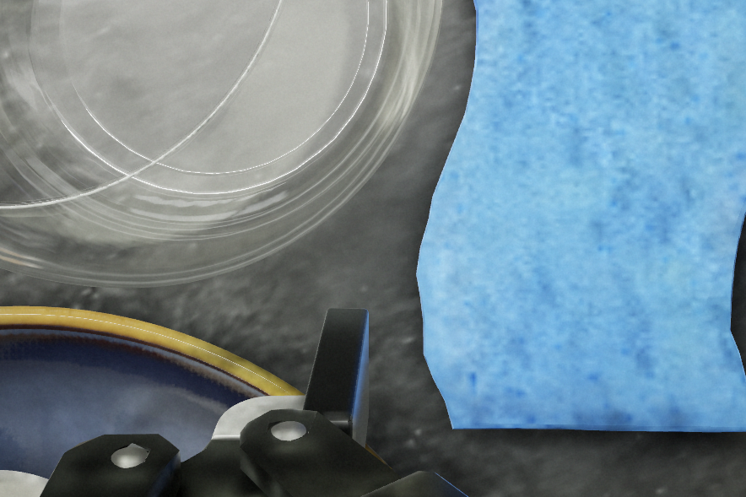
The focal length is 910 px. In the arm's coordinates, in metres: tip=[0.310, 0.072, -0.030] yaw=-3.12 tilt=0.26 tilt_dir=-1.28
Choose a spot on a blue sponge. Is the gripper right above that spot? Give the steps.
Blue sponge: at (575, 313)
Going straight down, the gripper lands at: (581, 317)
Offset right in the image ≈ -0.001 m
Offset up in the image ≈ 0.000 m
Image right, in the arm's axes = (cos(yaw), sin(yaw)) = (cos(-3.12), sin(-3.12)) = (-1.000, -0.022)
Image up, in the arm's axes = (-sin(yaw), cos(yaw)) = (0.022, -1.000)
Move = offset right × image right + offset up × image up = -0.001 × (-1.000, -0.022) + 0.000 × (0.022, -1.000) = (0.001, 0.000) m
New position = tip + move = (0.310, 0.072) + (0.001, 0.000) = (0.311, 0.072) m
Distance to move = √(0.001² + 0.000²) = 0.001 m
Lined up (within 0.02 m)? 0.001 < 0.02, so yes
